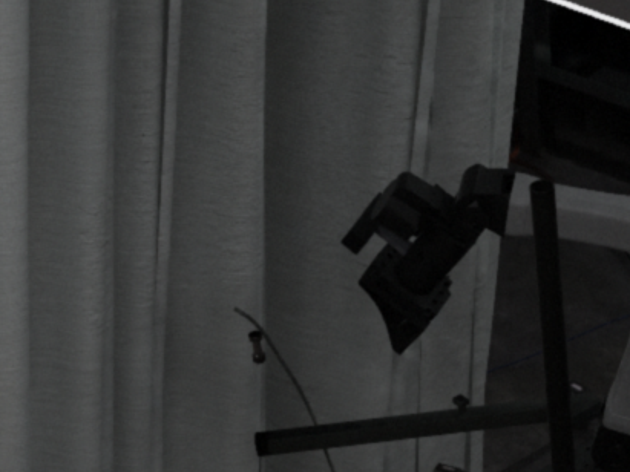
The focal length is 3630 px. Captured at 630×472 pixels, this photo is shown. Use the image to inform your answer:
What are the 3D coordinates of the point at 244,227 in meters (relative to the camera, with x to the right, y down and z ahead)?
(-0.087, -0.010, 4.470)

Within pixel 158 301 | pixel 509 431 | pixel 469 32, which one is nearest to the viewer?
pixel 158 301

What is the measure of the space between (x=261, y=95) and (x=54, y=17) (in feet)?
1.24

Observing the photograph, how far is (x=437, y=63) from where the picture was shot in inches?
186.54

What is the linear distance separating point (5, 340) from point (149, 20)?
1.411 feet

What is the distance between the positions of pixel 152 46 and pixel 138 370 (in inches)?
16.41

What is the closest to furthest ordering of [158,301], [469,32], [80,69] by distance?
[80,69], [158,301], [469,32]

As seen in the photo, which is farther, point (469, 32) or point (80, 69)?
point (469, 32)

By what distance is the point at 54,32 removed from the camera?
4127 millimetres

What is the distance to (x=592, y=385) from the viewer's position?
21.072 ft

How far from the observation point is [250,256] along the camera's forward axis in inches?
176.73

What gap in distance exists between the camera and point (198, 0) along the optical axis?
437.6 cm

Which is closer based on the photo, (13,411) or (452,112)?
(13,411)

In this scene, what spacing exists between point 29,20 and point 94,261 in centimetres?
30.4

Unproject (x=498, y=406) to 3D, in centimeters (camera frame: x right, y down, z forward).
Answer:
(20.9, 19.4, 412.5)

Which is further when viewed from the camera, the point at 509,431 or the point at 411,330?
the point at 509,431

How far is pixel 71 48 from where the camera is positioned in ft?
13.54

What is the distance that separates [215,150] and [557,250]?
2.057 feet

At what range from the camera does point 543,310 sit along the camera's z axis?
4001mm

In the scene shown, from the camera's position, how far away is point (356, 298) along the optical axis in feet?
15.60

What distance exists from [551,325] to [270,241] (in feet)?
2.78

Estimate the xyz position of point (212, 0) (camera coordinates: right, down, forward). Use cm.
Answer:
(-12.4, -28.3, 436.6)

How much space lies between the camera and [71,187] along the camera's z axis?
4194mm
